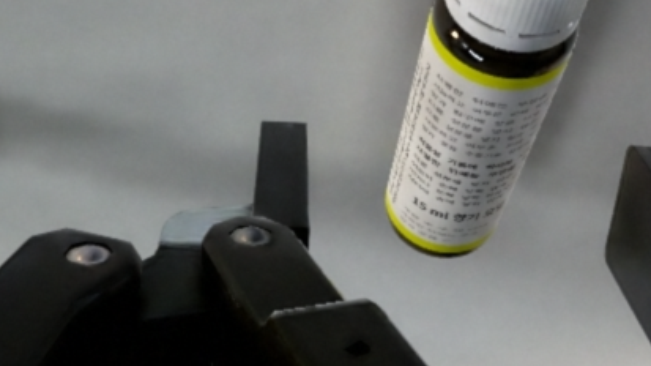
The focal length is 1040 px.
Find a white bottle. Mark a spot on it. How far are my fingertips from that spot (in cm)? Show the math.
Where the fingertips would meet: pixel (457, 178), depth ≈ 17.3 cm
White bottle: pixel (483, 89), depth ≈ 16.4 cm
Ahead = object depth - fingertip depth = 16.4 - 17.3 = -0.9 cm
Right of the fingertips ≈ 0.3 cm
Down from the fingertips ≈ -1.4 cm
Straight-line distance = √(ahead² + right² + down²) = √((-0.9)² + 0.3² + (-1.4)²) = 1.7 cm
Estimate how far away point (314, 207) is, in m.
0.24
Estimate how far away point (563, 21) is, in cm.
15.3
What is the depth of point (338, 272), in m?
0.27
